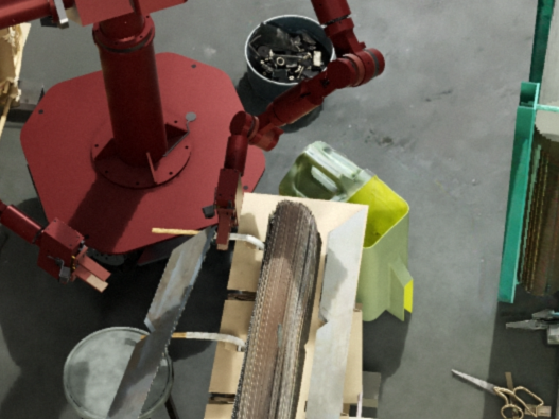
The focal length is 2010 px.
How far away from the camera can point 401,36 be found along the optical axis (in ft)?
18.20

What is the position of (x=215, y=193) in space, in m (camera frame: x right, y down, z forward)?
(-0.138, -0.035, 4.371)

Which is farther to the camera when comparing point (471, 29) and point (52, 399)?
point (471, 29)

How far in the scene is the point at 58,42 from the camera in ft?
18.29

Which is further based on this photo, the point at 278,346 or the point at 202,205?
the point at 202,205

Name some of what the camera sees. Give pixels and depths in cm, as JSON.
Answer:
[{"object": "flat grey panel", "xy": [147, 358], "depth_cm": 429.2}]

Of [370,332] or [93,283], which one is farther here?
[370,332]

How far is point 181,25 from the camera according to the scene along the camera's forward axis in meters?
5.60

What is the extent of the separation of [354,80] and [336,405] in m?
0.69

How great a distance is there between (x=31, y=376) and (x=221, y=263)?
1.853ft

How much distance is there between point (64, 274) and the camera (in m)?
4.10

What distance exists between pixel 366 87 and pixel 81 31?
81.9 cm

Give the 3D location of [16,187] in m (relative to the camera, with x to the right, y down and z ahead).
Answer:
(-0.693, -0.059, 5.301)

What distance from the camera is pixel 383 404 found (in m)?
4.89

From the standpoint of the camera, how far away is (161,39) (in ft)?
18.28

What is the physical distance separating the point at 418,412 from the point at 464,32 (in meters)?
1.20

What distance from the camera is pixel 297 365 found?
4260 mm

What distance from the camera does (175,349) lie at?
16.413 feet
